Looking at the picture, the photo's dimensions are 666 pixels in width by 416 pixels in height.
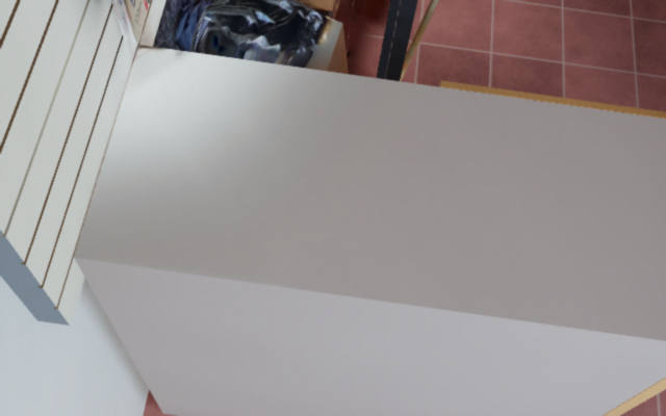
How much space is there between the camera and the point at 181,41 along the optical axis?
2162 millimetres

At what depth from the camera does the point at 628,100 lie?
10.701ft

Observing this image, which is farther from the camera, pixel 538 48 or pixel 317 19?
pixel 538 48

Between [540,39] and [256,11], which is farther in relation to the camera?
[540,39]

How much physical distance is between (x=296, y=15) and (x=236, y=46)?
0.616 ft

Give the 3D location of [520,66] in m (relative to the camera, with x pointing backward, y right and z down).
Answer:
(-3.309, 0.796, -0.602)

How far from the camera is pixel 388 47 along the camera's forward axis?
9.576ft

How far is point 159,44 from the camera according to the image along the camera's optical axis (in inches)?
76.91

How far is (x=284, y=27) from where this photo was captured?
195.4 cm

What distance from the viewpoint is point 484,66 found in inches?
129.79

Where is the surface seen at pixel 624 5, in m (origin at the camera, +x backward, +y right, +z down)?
(-3.505, 1.311, -0.909)

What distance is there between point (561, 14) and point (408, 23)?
1665 millimetres

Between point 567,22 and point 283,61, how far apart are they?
1.965 m

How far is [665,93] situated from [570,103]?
187.6 centimetres

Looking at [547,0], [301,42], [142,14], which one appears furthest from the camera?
[547,0]

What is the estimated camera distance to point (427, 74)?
3.257 metres

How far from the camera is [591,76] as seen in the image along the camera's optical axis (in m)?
3.308

